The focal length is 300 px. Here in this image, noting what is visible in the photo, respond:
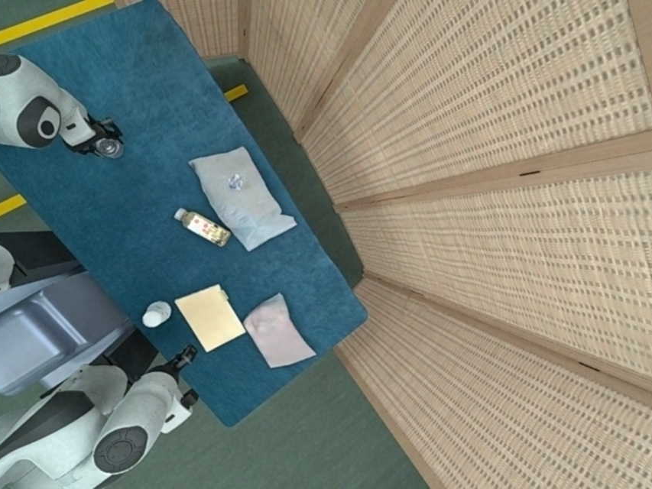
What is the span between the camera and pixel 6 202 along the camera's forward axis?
5.153 feet

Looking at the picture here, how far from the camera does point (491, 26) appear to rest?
0.520 meters

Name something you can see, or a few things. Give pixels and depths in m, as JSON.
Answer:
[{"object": "pinkish bag", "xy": [275, 331], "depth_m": 1.143}, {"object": "paper cup", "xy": [154, 316], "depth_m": 1.003}, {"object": "yellow notebook", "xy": [224, 325], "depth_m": 1.136}, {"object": "grey bag", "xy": [234, 201], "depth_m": 1.073}]

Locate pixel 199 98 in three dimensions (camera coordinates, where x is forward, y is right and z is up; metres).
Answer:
(1.073, -0.439, 0.511)

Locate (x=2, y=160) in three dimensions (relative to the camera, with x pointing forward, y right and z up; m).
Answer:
(0.952, -0.957, 0.249)

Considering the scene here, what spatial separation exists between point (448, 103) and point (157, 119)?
93.3 cm

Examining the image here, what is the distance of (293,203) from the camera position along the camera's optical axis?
118.1 centimetres

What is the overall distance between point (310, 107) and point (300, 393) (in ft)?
5.829

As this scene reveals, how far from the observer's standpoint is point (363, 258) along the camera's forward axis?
1.961 metres

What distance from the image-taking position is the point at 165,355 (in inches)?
43.27

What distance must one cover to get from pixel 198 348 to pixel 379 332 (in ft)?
2.621

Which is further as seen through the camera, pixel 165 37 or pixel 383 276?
pixel 383 276

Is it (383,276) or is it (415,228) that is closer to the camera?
(415,228)

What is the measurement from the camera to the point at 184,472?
73.48 inches

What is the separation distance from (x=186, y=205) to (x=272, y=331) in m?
0.554

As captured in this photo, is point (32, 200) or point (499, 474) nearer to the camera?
point (499, 474)

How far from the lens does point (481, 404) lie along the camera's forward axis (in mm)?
825

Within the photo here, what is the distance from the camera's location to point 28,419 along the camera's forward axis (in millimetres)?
501
